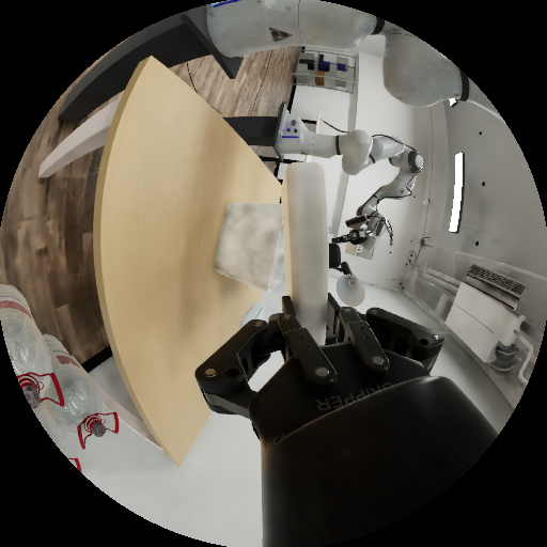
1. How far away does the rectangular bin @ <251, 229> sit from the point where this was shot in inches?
17.2
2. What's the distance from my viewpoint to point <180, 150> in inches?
9.1
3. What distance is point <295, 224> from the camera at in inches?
5.2
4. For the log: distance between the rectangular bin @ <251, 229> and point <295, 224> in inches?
12.6
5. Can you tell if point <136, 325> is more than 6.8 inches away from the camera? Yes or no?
Yes.
